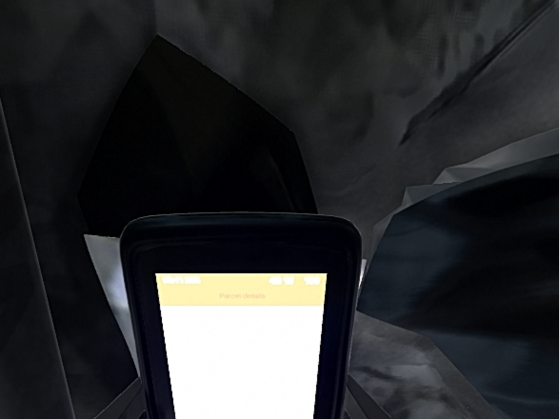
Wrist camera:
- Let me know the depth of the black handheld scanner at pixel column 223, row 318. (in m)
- The camera is 0.10 m from the black handheld scanner at pixel column 223, row 318.
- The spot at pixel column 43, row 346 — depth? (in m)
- Roughly 0.14 m.
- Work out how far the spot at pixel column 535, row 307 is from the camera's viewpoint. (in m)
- Around 0.18 m.
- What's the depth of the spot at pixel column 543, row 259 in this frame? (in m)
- About 0.15 m.
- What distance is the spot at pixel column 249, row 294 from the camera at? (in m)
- Approximately 0.10 m.
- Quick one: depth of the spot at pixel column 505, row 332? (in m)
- It's roughly 0.19 m from the lens.
